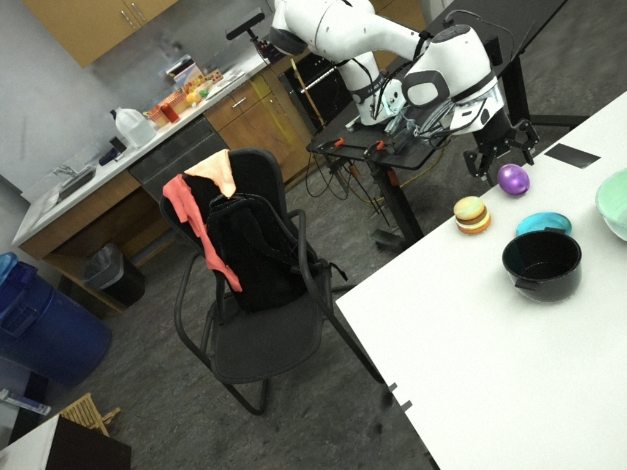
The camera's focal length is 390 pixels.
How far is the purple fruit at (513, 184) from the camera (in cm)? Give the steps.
Real size ~ 7.0 cm
Edge pixels: (513, 164), (513, 195)
Apparent size = 195 - 164 = 31 px
Depth = focal length * real size / apparent size = 390 * 7.0 / 31 = 88.1 cm
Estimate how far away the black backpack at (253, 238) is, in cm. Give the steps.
Real size ~ 46.3 cm
Edge pixels: (248, 194), (263, 310)
Apparent size = sqrt((263 - 248)**2 + (310 - 194)**2) = 117 px
Depth = focal length * real size / apparent size = 390 * 46.3 / 117 = 154.3 cm
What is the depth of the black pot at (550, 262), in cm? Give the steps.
Real size ~ 12.9 cm
Edge pixels: (529, 232), (563, 299)
Apparent size = sqrt((563 - 529)**2 + (299 - 232)**2) = 75 px
Depth = focal length * real size / apparent size = 390 * 12.9 / 75 = 67.1 cm
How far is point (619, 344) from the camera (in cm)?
59.8
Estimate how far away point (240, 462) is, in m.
1.658
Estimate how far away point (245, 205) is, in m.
1.385
